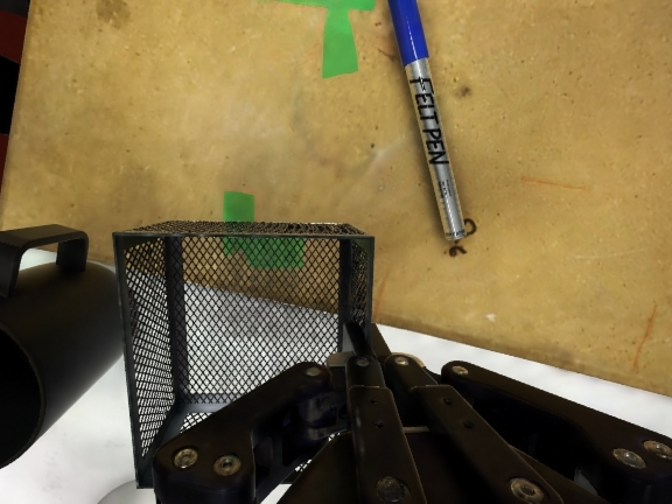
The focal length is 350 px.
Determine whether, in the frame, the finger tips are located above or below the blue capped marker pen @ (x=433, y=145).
below
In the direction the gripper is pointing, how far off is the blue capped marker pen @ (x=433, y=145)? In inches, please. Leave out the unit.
3.0
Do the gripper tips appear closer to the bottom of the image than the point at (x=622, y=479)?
no
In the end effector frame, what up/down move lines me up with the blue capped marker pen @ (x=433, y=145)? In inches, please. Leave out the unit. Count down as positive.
-3.9
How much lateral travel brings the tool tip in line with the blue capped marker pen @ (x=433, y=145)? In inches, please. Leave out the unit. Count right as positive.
2.4
